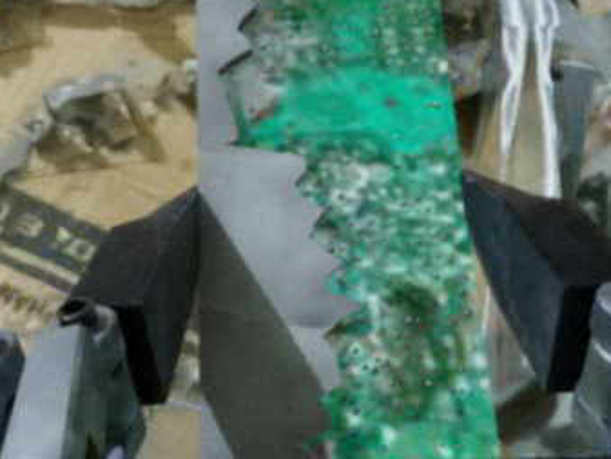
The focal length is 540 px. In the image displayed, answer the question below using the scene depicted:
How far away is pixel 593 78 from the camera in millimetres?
222

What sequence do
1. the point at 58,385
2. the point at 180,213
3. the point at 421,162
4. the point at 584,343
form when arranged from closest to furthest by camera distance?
1. the point at 58,385
2. the point at 584,343
3. the point at 180,213
4. the point at 421,162

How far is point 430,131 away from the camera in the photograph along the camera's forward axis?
13.2 cm

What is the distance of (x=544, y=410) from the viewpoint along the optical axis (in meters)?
0.183

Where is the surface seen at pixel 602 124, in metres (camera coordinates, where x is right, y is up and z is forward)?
(0.116, 0.042, 0.220)

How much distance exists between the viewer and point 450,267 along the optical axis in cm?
12.5

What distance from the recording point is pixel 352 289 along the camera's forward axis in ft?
0.408

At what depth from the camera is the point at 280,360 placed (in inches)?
4.64

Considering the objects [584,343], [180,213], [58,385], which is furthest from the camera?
[180,213]

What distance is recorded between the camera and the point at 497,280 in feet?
0.353

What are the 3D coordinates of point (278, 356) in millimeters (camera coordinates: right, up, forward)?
(-6, -27, 118)

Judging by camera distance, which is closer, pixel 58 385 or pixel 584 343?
pixel 58 385

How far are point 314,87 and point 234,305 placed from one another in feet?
0.187

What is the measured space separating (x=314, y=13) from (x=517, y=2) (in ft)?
0.387

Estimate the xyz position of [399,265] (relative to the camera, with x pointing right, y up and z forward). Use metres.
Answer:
(0.021, -0.008, 0.125)

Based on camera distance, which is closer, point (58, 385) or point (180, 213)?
point (58, 385)

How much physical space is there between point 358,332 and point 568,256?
0.050 m

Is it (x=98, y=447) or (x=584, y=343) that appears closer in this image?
(x=98, y=447)

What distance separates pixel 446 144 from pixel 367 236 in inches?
1.16

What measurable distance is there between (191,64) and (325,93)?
0.324 feet

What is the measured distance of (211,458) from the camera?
0.114 metres

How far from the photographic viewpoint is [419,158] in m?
0.130

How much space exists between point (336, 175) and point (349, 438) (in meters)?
0.059
